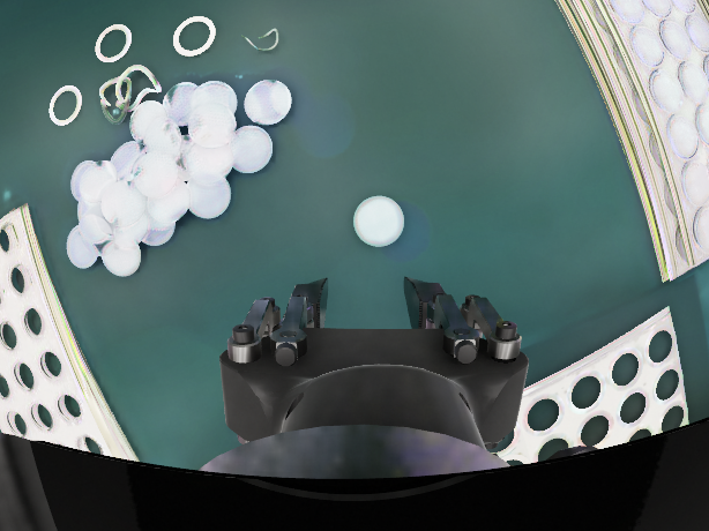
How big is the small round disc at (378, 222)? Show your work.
Real size ≈ 3.2 cm
Edge pixels: (378, 196), (378, 246)
Size in pixels = 246 − 196 = 50 px
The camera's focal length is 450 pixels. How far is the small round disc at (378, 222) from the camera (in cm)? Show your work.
Depth = focal length × real size / size in pixels = 450 × 3.2 / 50 = 28.8 cm
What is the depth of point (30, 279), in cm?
29.8
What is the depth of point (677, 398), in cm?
24.3
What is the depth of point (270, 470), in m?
0.045
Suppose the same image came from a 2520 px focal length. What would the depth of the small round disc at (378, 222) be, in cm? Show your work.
Depth = focal length × real size / size in pixels = 2520 × 3.2 / 50 = 161.3 cm
